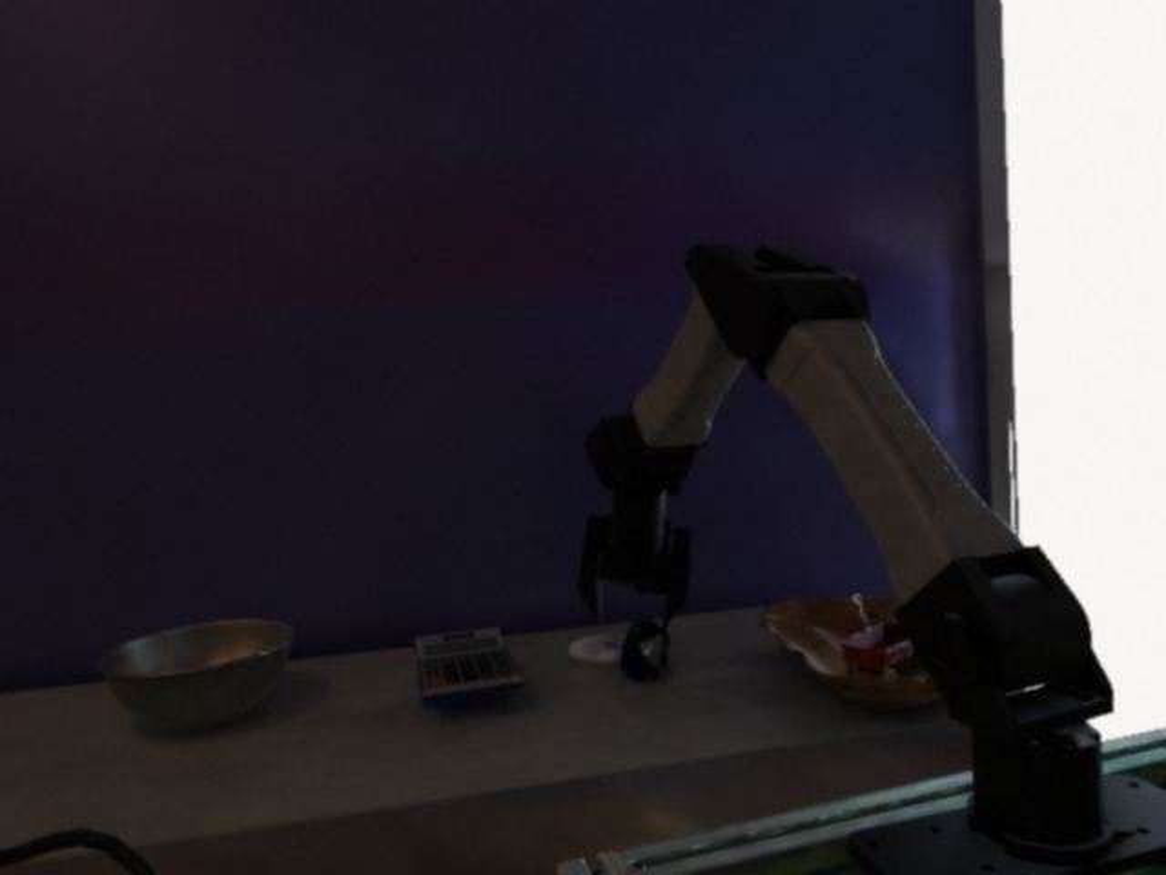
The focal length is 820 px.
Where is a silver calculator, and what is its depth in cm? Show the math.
Pixel: (454, 653)
Edges: (419, 670), (511, 656)
Apparent size = sqrt((511 - 419)^2 + (670 - 656)^2) = 93 px
True size ≈ 9.9 cm
Depth = focal length * true size / apparent size = 820 * 9.9 / 93 = 87.3 cm
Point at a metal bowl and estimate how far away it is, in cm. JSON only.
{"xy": [204, 691], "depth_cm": 80.8}
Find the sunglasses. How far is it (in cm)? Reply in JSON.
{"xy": [627, 662], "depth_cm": 92.5}
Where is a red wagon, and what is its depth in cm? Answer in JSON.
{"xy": [871, 648], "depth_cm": 85.9}
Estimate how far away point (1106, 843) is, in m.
0.421
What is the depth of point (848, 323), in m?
0.575
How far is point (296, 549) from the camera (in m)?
1.078
